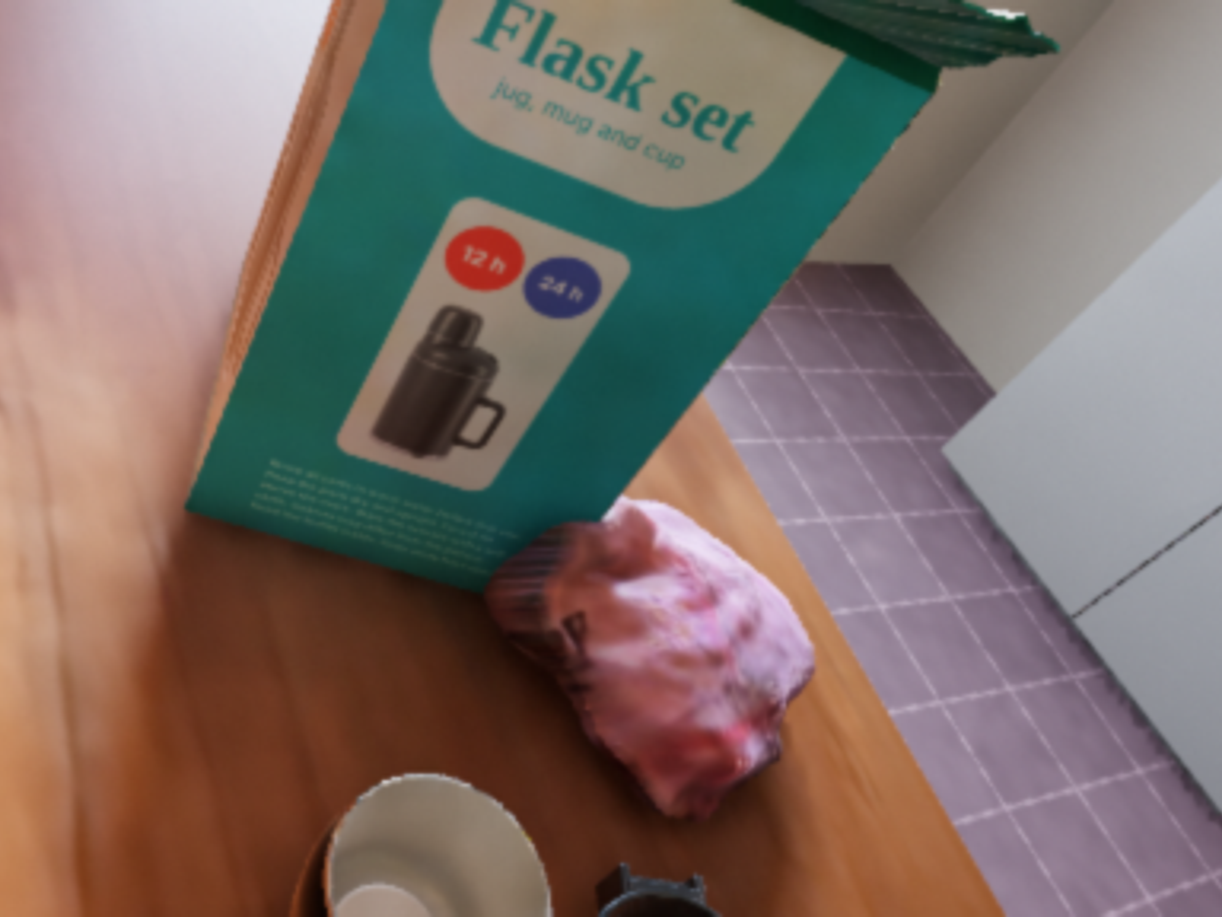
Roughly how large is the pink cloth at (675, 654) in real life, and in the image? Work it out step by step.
True span ≈ 12.6 cm
Opposite edges: (567, 522), (767, 766)
Apparent span = √((767 - 567)² + (766 - 522)²) = 315 px
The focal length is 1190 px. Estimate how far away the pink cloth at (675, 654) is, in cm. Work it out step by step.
Distance from the camera = focal length · true span / apparent span = 1190 · 12.6 / 315 = 47.6 cm
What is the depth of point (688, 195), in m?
0.367
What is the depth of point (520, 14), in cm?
32.7
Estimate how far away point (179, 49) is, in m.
0.692
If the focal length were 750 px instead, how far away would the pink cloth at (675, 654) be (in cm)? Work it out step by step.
Distance from the camera = focal length · true span / apparent span = 750 · 12.6 / 315 = 30.0 cm
